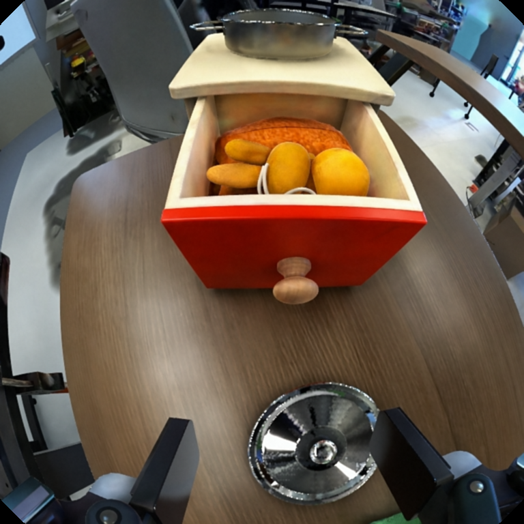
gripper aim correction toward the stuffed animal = 0 inches to the right, then 4 inches up
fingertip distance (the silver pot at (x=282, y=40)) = 8 inches
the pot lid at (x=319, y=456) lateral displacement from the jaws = 1 inch to the right
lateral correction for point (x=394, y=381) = 4 inches to the right
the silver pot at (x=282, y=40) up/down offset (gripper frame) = 8 inches up
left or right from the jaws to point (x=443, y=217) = Right
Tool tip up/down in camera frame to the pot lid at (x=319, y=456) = Down
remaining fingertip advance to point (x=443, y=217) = 6 inches
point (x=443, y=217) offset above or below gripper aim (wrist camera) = 4 inches up
